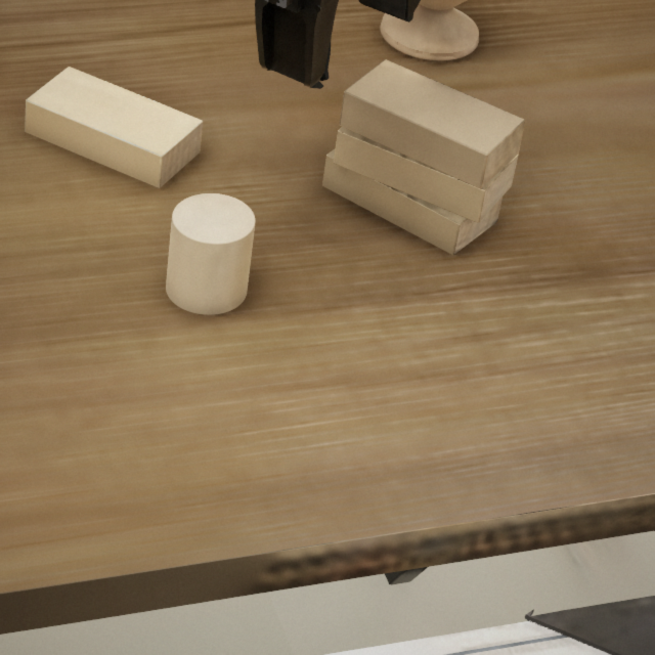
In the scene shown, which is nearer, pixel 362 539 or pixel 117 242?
pixel 362 539

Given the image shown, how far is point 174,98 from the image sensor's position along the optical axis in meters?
0.814

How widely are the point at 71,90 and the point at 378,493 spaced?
22.2cm

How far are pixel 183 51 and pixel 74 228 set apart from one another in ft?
0.424

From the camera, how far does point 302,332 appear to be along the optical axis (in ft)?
2.336

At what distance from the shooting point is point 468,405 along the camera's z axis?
69.3 centimetres

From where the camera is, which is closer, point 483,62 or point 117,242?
point 117,242

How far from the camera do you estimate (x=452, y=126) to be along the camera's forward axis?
0.740 m

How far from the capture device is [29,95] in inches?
31.63

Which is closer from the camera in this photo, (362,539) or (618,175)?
(362,539)

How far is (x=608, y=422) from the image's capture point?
2.279 ft

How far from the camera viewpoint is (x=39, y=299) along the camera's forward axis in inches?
27.91

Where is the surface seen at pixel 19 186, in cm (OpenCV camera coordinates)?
(-11.2, -5.1, 75.7)

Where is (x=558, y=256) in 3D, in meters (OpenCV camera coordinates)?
(0.085, -0.026, 0.763)

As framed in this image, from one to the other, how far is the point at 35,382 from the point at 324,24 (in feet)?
0.501

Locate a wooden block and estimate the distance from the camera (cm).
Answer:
(448,123), 74.2 cm

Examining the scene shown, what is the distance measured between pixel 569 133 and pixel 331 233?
126 mm

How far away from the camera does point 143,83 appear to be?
0.820 metres

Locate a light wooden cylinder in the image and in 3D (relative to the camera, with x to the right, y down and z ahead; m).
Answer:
[208, 288], at (-0.040, -0.013, 0.705)
